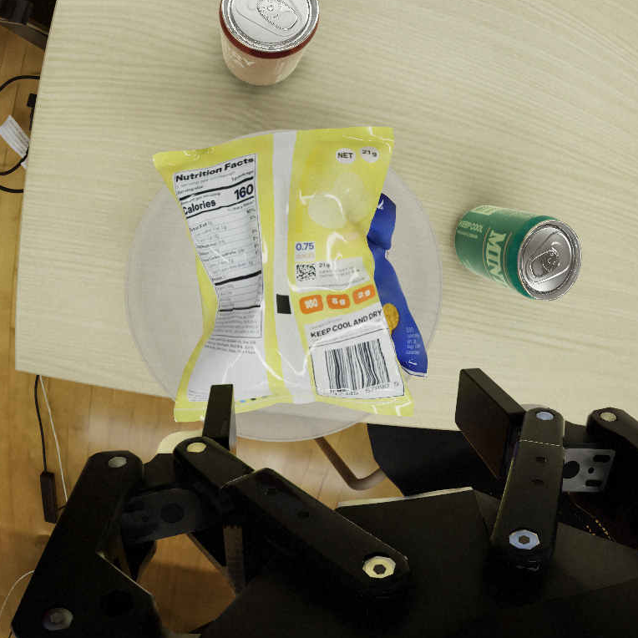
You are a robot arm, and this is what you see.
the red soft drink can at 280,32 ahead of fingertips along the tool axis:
5 inches
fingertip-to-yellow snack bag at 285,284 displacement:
1 inch left, 1 inch up and 3 inches forward
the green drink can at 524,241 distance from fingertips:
7 inches
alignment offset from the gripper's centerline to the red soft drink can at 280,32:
1 inch left, 6 inches up
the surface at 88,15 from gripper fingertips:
13 inches
